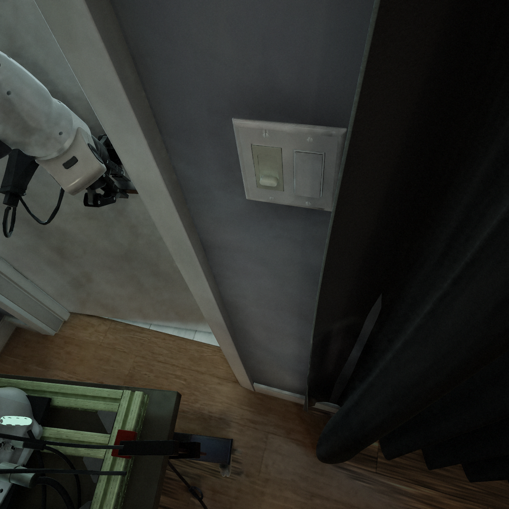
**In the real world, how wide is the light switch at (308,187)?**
around 29 millimeters

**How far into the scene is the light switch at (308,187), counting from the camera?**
around 433 millimeters

